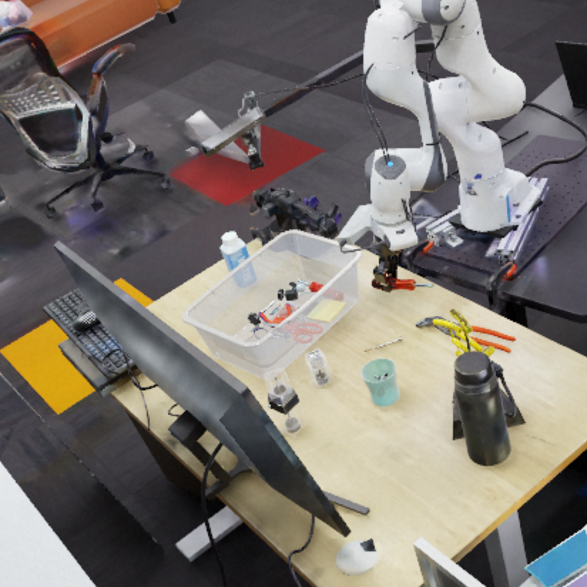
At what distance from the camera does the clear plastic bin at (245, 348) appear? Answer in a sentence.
From the viewpoint of this photo, the clear plastic bin at (245, 348) is 2.17 m away.
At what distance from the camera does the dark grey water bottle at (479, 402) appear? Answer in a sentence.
From the viewpoint of this photo, the dark grey water bottle at (479, 402) is 1.76 m away.
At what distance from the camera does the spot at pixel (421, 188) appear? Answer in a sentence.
From the viewpoint of this photo, the spot at pixel (421, 188) is 2.19 m away.
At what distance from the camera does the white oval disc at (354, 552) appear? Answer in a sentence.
From the viewpoint of this photo, the white oval disc at (354, 552) is 1.77 m away.
